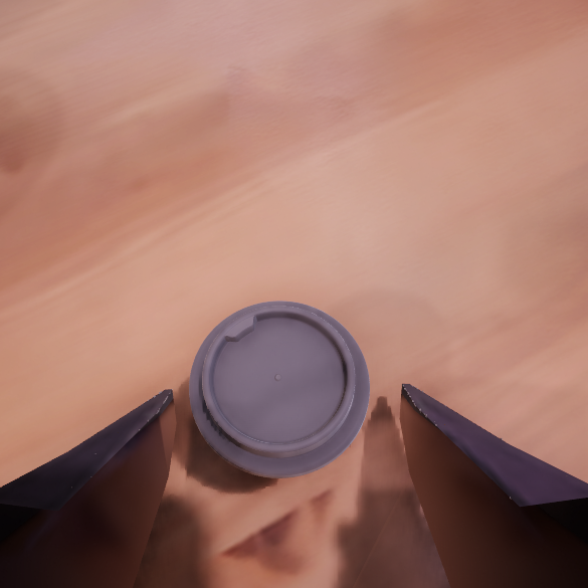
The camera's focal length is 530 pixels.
Which do the jaws come closer to, point column 75, row 313 or point column 102, row 61? Return JSON. Answer: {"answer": "point column 75, row 313"}
Give the along-axis distance from the fingertip plane to point column 151, row 15. Answer in centimeters. Return JSON. Answer: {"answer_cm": 12.2}
Give me the side offset to point column 151, row 15, measured from the fingertips. Answer in centimeters. Return JSON. Count right as positive. Answer: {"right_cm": -5.4}
